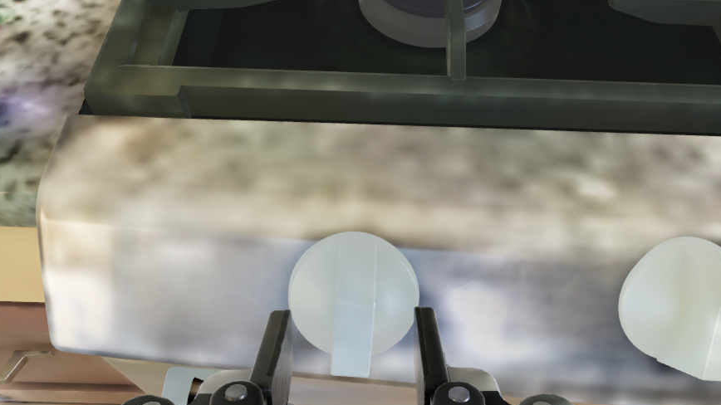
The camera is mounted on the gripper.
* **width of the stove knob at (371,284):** 0.050 m
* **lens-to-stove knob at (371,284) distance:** 0.189 m
